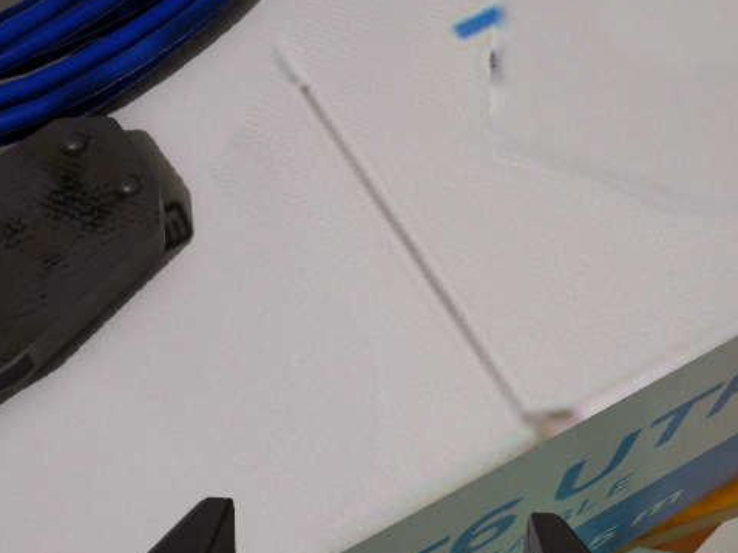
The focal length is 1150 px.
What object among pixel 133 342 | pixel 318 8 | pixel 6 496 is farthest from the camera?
pixel 318 8

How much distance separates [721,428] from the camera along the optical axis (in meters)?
0.410

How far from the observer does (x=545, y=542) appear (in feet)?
0.340

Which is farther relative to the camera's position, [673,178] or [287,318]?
[673,178]

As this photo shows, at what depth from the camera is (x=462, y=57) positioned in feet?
1.146

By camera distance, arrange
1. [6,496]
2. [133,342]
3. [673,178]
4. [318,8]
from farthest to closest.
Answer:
1. [318,8]
2. [673,178]
3. [133,342]
4. [6,496]

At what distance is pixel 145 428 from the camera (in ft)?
0.952

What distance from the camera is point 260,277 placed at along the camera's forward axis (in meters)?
0.312

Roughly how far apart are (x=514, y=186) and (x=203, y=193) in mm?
88

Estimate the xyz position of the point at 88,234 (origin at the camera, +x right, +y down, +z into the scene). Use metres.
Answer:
(-0.073, -0.011, 0.302)

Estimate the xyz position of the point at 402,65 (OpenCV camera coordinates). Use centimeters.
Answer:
(1.0, -6.4, 34.8)

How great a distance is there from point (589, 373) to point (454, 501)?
0.159 feet

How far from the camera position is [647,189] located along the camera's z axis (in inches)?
12.91

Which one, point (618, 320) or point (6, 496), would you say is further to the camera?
point (618, 320)

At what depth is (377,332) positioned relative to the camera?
0.304 meters

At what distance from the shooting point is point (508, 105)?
341mm

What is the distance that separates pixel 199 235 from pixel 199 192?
1.4 cm

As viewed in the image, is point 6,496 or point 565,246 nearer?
point 6,496

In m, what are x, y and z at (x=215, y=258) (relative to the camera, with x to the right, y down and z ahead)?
(-0.042, -0.005, 0.314)

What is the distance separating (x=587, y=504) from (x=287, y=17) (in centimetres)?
19.1

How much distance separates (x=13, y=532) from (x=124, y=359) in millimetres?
50

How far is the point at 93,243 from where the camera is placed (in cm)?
30.0

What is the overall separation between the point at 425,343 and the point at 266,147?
0.076m
